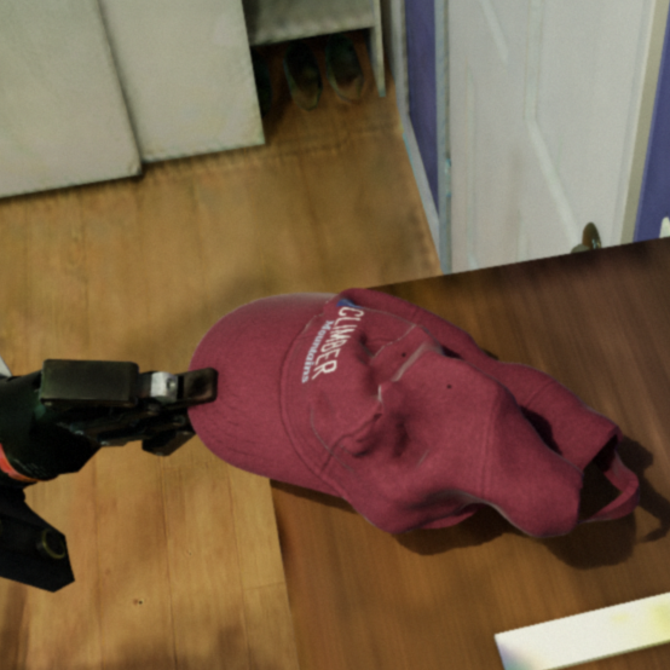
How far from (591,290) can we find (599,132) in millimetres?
598

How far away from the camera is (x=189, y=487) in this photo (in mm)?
2586

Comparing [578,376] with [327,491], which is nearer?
[327,491]

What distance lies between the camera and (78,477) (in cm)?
262.6

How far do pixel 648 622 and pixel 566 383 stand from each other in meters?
0.18

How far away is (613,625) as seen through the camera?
2.393ft

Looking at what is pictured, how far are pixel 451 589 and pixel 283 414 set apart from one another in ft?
0.48

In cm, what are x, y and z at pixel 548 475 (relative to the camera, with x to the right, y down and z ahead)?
(11.6, 7.7, 68.7)

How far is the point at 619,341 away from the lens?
86.5 centimetres

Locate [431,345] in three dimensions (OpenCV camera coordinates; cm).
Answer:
(5.4, 0.6, 71.6)

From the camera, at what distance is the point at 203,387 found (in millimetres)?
786

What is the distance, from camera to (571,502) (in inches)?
26.92

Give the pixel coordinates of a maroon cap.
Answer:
(294,390)

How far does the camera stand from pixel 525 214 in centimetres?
193.6

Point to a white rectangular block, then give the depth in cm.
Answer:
[533,645], 72.6 cm

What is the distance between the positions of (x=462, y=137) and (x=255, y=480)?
2.632 feet

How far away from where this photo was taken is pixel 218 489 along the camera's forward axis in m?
2.58
